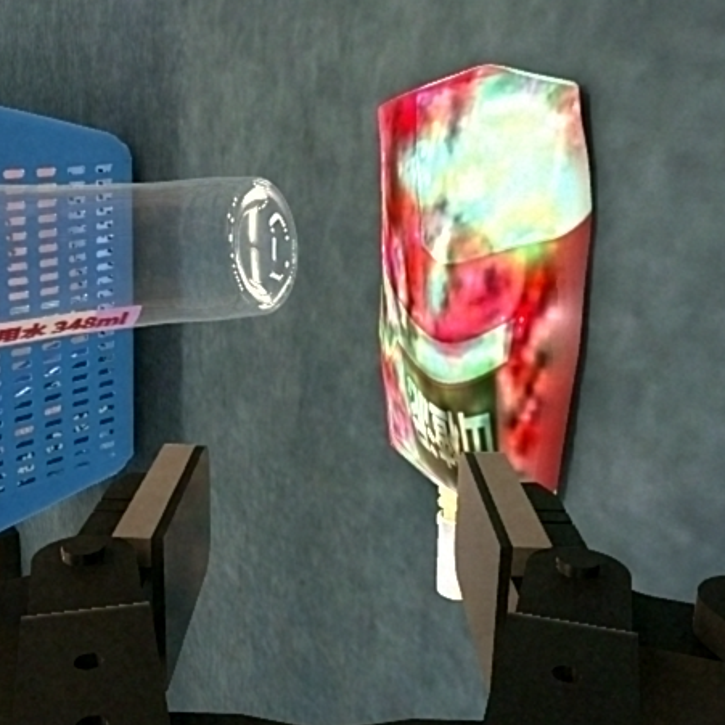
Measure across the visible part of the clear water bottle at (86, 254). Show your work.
Actual span ≈ 5.4 cm
Opposite edges: (78, 185), (96, 330)
Span in pixels = sqrt((96 - 78)^2 + (330 - 185)^2) = 146 px
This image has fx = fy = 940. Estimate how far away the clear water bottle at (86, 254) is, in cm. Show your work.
Distance = focal length * actual span / span in pixels = 940 * 5.4 / 146 = 34.8 cm
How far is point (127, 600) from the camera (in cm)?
10.2
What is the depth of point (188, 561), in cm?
13.8
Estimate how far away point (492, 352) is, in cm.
27.6
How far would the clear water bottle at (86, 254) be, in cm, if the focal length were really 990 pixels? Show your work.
Distance = focal length * actual span / span in pixels = 990 * 5.4 / 146 = 36.6 cm
